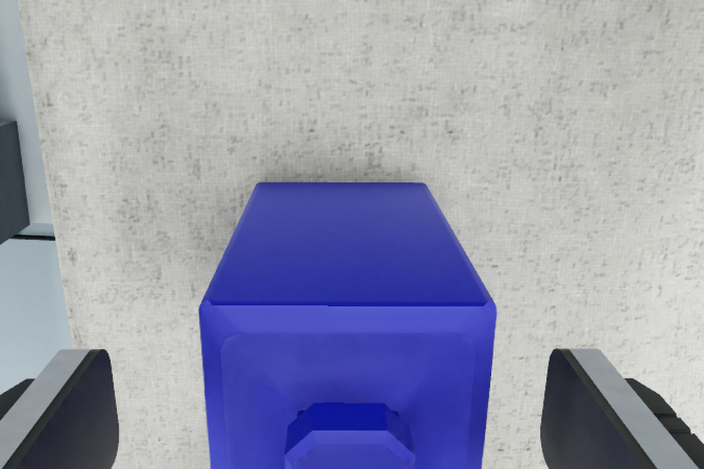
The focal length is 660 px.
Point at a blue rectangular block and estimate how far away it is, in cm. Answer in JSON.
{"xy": [313, 458], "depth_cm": 8.4}
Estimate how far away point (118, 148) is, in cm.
16.6
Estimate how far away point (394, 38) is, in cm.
15.6
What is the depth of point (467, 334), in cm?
9.5
